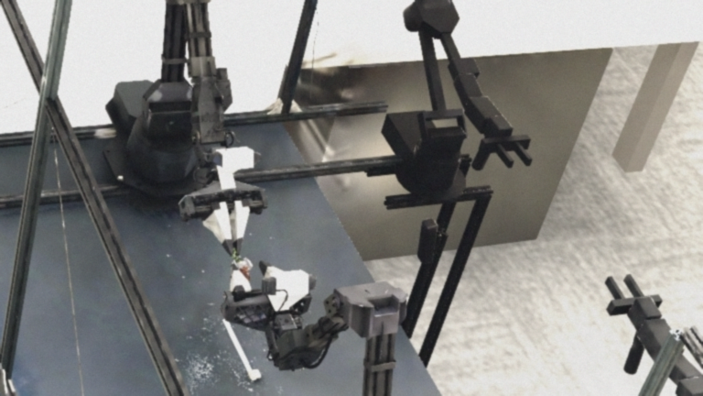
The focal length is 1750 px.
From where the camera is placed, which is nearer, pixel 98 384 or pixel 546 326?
pixel 98 384

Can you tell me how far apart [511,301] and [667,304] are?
44.7cm

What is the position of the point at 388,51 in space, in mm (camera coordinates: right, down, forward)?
(82, -323, 3877)

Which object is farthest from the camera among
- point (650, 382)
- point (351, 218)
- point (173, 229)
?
point (351, 218)

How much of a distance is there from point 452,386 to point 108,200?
1.232 meters

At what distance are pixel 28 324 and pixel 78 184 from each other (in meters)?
0.675

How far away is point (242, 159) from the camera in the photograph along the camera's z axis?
2987 mm

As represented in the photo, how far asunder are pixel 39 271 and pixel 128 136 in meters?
0.392

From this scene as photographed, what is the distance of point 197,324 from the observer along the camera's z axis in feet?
10.166

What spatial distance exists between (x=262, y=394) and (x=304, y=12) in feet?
2.710

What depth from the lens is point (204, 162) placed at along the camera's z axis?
3056mm

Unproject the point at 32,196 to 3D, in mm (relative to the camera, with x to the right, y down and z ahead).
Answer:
(-476, -2, 2618)

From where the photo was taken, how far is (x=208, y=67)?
309.5cm

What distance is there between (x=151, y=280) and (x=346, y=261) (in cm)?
38.8

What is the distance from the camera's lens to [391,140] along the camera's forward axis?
360.5cm

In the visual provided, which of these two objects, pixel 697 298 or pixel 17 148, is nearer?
pixel 17 148

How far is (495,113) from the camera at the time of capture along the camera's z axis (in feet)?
10.927

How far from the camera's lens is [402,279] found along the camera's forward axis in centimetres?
445.4

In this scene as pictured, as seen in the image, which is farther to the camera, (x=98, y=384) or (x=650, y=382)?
(x=98, y=384)

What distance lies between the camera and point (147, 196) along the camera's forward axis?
327.4 cm

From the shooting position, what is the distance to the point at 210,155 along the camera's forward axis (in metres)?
2.979

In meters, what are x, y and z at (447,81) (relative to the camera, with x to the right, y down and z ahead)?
(0.226, -0.275, 4.137)

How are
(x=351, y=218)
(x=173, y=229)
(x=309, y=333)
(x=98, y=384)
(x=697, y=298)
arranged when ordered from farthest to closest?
1. (x=697, y=298)
2. (x=351, y=218)
3. (x=173, y=229)
4. (x=98, y=384)
5. (x=309, y=333)
